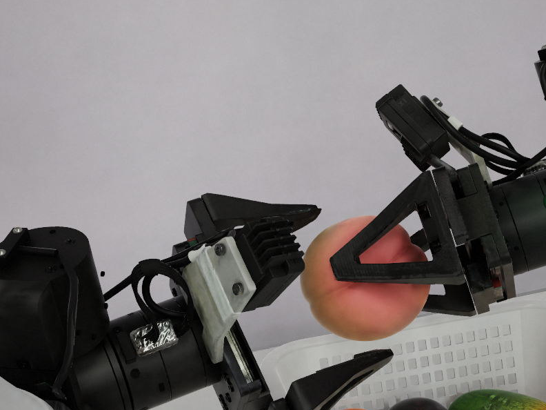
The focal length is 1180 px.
How far is pixel (263, 248) located from the white plastic basket near (543, 353)? -> 42.3 centimetres
How far is pixel (516, 110) located from pixel (18, 36)? -> 49.7 centimetres
How far is pixel (224, 129) located from pixel (513, 368)? -> 34.8 centimetres
How far is pixel (135, 173) located from pixel (62, 36)? -> 14.4 centimetres
What's the camera's distance to pixel (263, 248)? -> 62.3 centimetres
Relative to the camera, is pixel (516, 110) farther off than the white plastic basket near (543, 353)? Answer yes or no. -> Yes
is pixel (513, 368) closer than 140 centimetres to the camera
Answer yes or no. -> Yes
